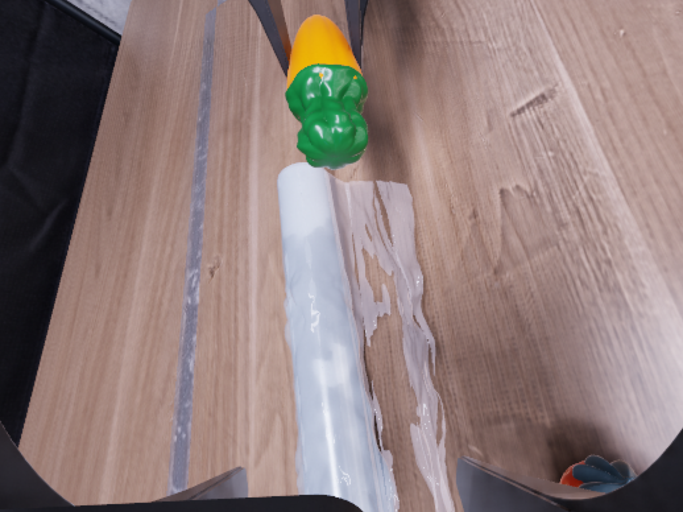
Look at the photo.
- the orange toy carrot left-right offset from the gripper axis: left: 1.4 cm
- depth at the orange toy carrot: 19.0 cm
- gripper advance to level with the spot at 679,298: 7.3 cm
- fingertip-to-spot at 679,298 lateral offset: right: 16.6 cm
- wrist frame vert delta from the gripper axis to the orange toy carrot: up: 12.8 cm
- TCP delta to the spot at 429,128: right: 6.9 cm / up: 8.5 cm / forward: 22.6 cm
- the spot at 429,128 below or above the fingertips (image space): above
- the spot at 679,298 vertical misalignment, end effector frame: up: 2.0 cm
